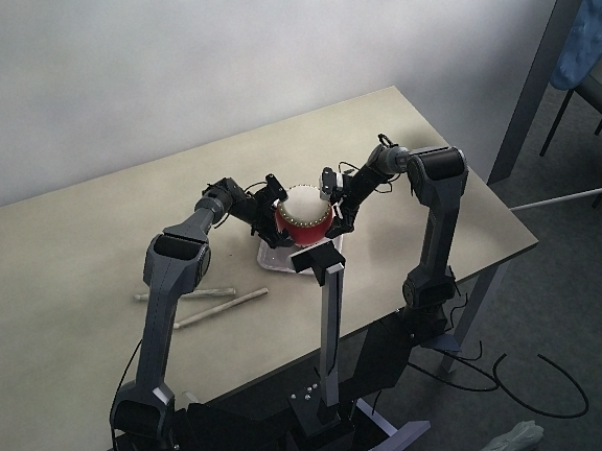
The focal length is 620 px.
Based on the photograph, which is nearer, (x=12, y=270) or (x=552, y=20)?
(x=12, y=270)

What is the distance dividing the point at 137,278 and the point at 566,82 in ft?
6.052

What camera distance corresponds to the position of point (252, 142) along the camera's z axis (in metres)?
1.754

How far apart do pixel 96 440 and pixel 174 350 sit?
0.228m

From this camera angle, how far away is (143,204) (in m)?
1.601

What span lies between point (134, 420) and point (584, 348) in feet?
5.721

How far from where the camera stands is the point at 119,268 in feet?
4.839

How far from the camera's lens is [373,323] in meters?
1.375

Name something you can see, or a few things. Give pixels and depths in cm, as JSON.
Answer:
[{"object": "wooden drumstick", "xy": [221, 308], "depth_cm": 139.7}]

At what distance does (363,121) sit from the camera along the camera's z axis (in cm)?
182.3

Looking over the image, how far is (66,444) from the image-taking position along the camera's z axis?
1.218 m

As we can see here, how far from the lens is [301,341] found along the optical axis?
53.70 inches

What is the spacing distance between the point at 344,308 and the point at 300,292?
0.109 meters

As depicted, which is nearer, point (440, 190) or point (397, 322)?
point (440, 190)

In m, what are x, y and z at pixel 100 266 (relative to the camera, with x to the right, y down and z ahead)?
(-0.466, 0.096, 1.478)

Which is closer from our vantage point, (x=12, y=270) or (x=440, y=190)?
(x=440, y=190)

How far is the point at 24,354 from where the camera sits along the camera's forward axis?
4.377ft

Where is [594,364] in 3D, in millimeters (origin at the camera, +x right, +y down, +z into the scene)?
(1050, 500, 2164)
